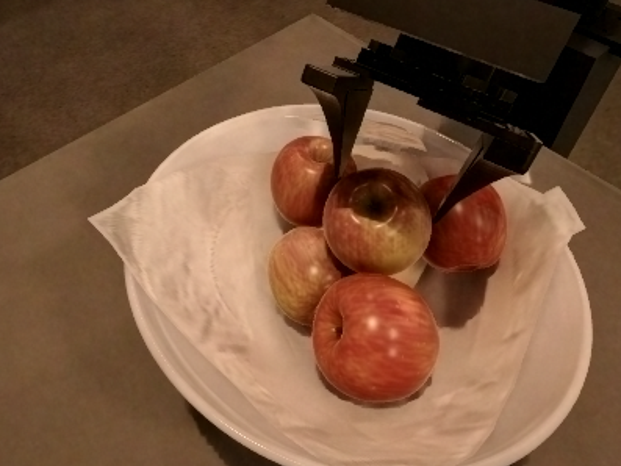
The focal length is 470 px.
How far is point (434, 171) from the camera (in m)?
0.434
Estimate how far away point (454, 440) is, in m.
0.257
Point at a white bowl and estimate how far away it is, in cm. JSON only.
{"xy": [565, 308], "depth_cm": 31.7}
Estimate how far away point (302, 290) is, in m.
0.352
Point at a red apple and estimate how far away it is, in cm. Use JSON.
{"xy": [394, 343], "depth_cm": 28.5}
